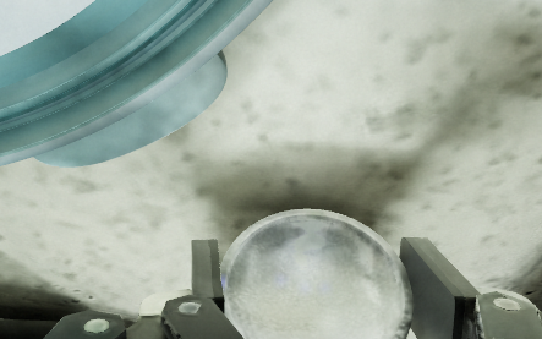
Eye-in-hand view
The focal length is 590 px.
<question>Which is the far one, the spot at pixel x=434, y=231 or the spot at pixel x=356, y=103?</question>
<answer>spot at pixel x=434, y=231</answer>
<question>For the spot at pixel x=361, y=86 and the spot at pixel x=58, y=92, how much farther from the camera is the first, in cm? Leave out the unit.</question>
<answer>2.0</answer>
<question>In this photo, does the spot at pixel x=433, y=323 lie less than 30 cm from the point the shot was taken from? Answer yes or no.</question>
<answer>Yes</answer>
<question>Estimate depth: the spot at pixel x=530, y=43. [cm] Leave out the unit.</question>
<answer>14.3</answer>
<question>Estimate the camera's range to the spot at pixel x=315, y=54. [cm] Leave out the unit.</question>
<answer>14.0</answer>
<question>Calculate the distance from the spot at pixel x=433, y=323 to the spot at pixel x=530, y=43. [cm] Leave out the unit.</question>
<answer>6.9</answer>
